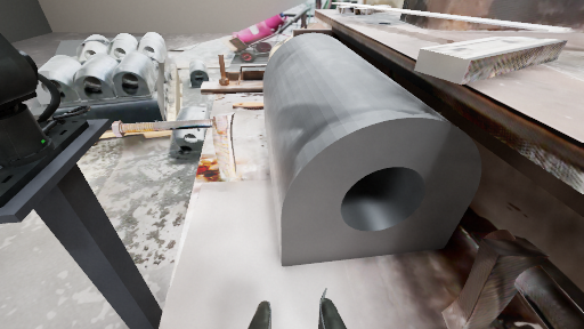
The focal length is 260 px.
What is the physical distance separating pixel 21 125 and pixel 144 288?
0.426m

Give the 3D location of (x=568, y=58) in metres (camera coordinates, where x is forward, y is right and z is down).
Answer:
(0.226, 0.241, -0.092)

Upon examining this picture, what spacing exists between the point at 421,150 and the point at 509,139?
5.3 cm

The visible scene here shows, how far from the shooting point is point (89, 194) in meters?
0.421

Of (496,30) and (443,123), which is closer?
(443,123)

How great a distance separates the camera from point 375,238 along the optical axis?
241 mm

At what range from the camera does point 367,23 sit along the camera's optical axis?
37.5cm

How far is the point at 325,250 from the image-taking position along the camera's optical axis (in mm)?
242

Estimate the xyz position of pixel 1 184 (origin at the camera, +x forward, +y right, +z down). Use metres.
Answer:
(0.293, -0.328, 0.023)

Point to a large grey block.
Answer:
(379, 192)

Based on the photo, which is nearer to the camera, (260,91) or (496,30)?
(496,30)

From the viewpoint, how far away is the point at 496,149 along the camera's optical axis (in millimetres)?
413

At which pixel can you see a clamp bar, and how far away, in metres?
[241, 87], 0.601 metres

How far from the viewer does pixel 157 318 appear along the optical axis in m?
0.646

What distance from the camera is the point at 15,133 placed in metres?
0.308

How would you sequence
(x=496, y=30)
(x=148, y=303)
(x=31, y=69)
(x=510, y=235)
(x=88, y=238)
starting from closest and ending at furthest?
(x=510, y=235) → (x=31, y=69) → (x=496, y=30) → (x=88, y=238) → (x=148, y=303)

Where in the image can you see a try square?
(499, 58)

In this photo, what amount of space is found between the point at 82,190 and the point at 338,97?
0.424 meters

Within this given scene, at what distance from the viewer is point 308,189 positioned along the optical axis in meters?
0.193

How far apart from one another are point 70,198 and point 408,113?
45.9cm
